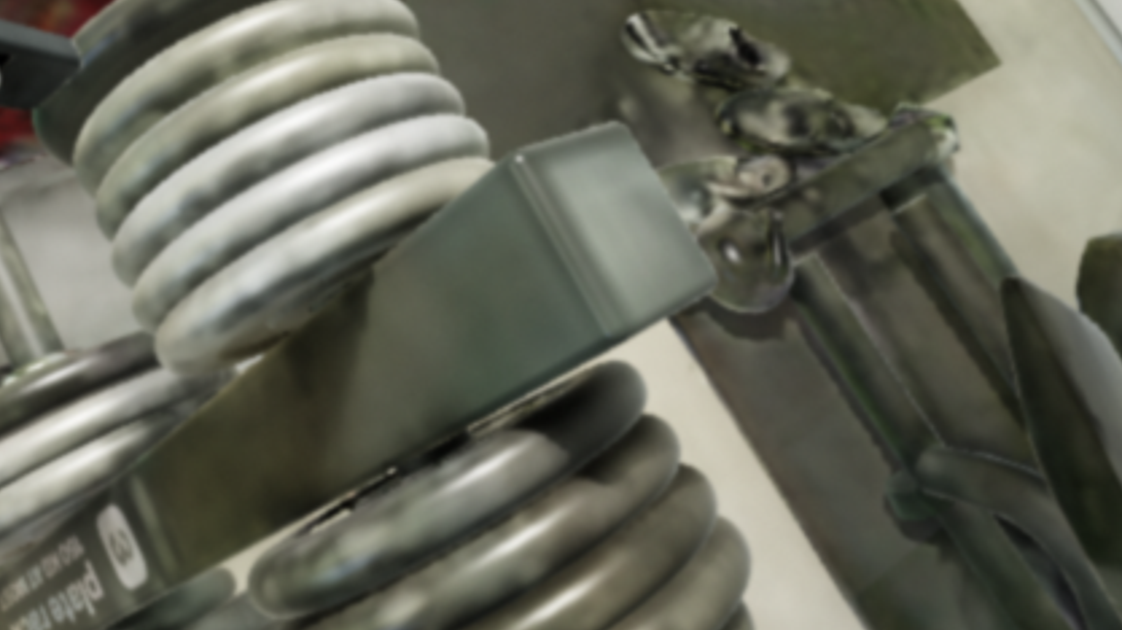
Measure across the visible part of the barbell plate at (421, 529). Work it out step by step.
Physical size ≈ 12.2 cm
Edge pixels: (253, 603), (645, 383)
Size in the image = √((645 − 253)² + (603 − 383)²) = 450 px
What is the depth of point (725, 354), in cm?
152.7
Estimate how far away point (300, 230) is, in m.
0.27
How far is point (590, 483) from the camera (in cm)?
25.6
